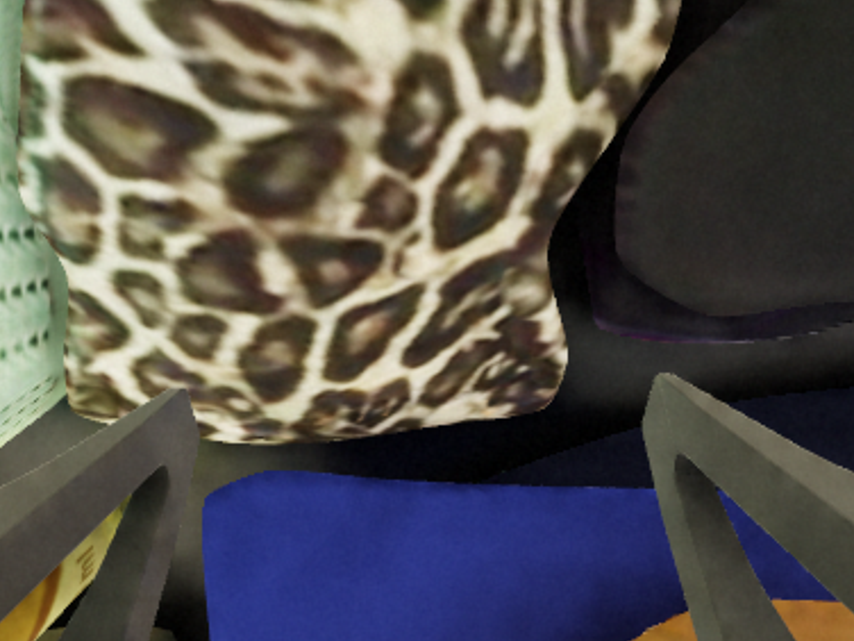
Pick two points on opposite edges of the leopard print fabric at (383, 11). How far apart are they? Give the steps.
Physical size ~ 15.5 cm
Edges: (25, 3), (676, 19)
Size in the image = sqrt((676 - 25)**2 + (19 - 3)**2) = 651 px
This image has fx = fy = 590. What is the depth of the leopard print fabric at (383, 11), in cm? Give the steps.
Depth = focal length * physical size / size in the image = 590 * 15.5 / 651 = 14.0 cm
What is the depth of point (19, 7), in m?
0.175
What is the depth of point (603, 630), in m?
0.154
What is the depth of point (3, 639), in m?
0.156
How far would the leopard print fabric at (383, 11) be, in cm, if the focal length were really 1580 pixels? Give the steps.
Depth = focal length * physical size / size in the image = 1580 * 15.5 / 651 = 37.6 cm
